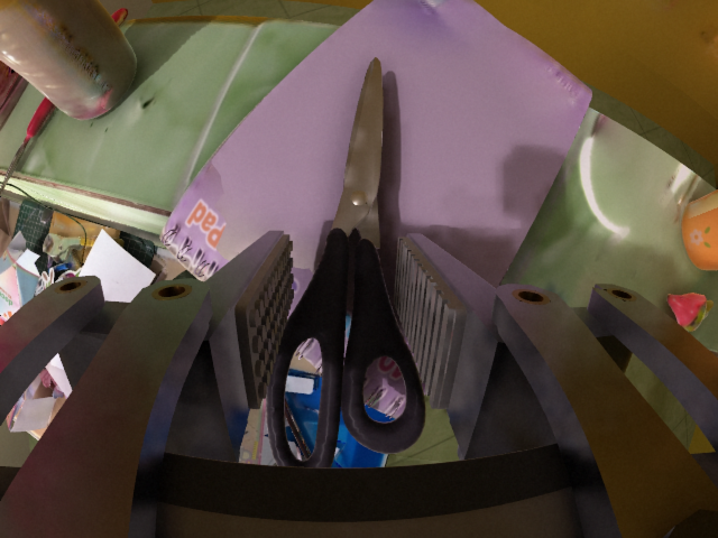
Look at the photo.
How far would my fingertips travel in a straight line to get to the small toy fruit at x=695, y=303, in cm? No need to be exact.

20 cm

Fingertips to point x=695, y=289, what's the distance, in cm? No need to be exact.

23 cm

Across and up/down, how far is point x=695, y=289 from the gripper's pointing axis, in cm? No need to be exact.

23 cm to the right, then 3 cm down

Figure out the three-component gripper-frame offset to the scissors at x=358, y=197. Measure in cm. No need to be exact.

1 cm to the right, then 2 cm up, then 1 cm forward

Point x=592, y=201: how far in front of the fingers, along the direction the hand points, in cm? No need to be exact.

5 cm

